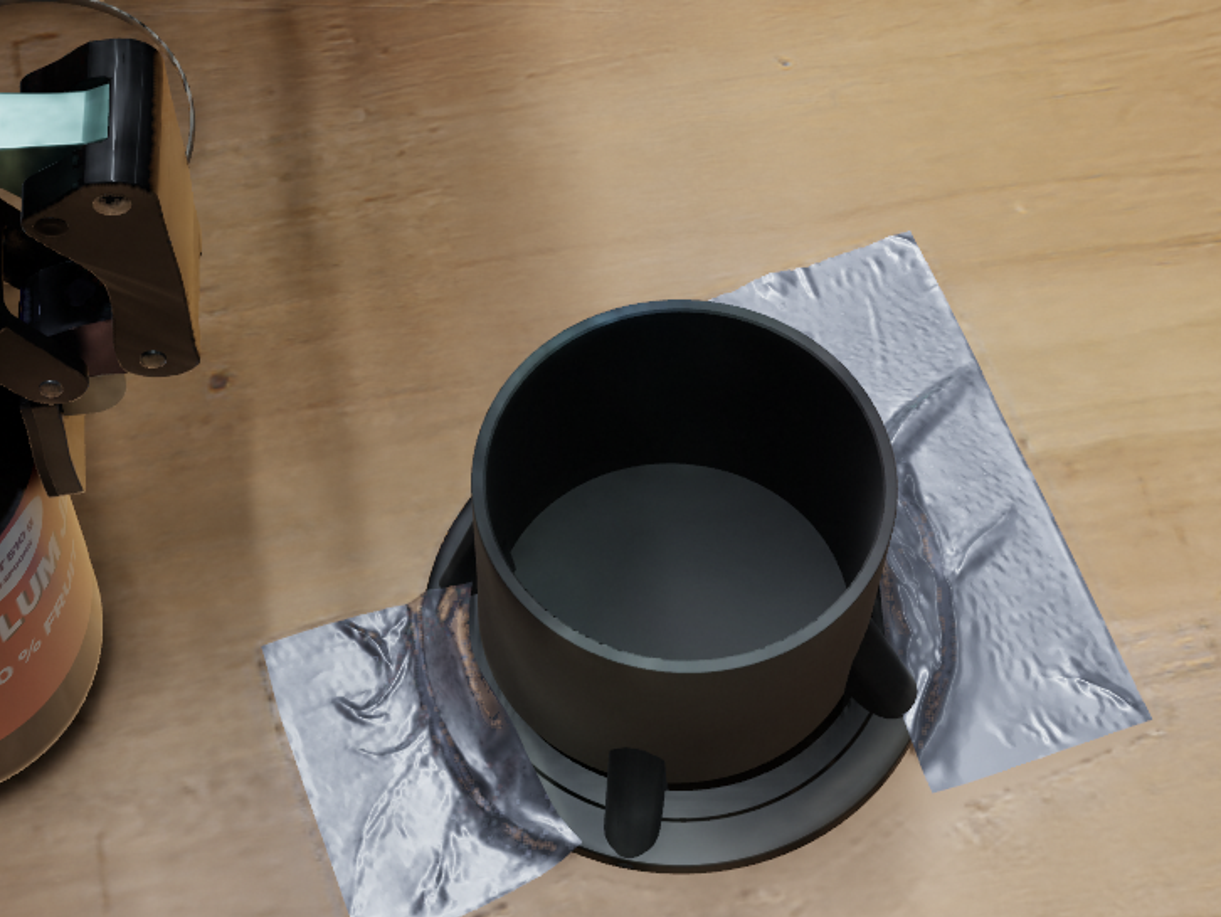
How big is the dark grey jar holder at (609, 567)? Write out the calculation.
True span ≈ 16.6 cm
Edge pixels: (286, 733), (1025, 461)
Apparent span = √((1025 − 286)² + (733 − 461)²) = 787 px
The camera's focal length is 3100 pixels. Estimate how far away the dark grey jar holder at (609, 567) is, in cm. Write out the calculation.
Distance from the camera = focal length × true span / apparent span = 3100 × 16.6 / 787 = 65.4 cm
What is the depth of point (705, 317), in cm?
59.9
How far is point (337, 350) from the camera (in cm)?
67.8
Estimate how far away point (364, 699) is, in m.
0.64
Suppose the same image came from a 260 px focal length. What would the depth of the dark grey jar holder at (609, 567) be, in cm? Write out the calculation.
Distance from the camera = focal length × true span / apparent span = 260 × 16.6 / 787 = 5.5 cm
